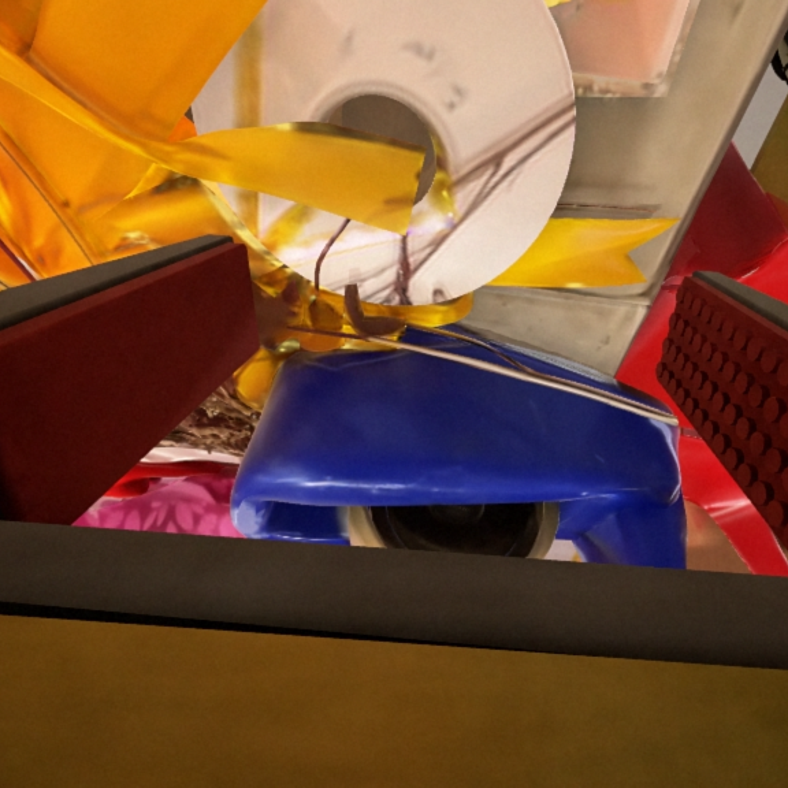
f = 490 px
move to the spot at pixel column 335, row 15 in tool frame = 3 centimetres to the left; 6 centimetres up; 4 centimetres forward
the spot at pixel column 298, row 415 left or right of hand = left
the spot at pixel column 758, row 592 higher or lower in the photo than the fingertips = lower
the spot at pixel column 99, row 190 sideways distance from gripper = 12 centimetres to the left
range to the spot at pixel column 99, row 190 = 16 centimetres
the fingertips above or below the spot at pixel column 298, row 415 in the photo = above
